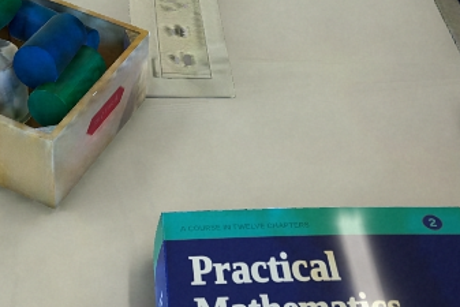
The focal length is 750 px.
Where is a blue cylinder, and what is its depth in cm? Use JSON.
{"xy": [33, 62], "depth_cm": 46.8}
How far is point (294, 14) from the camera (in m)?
0.658
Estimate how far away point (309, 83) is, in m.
0.596
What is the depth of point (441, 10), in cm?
67.0
